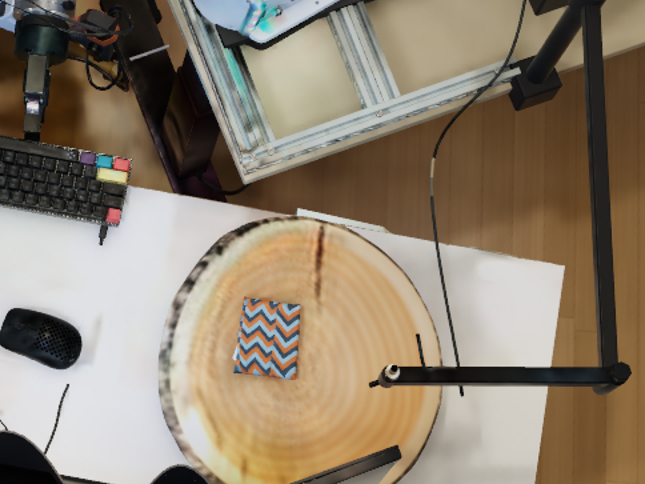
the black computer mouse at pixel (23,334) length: 0.1 m
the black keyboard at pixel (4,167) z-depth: 2.7 m
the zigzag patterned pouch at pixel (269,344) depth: 2.6 m
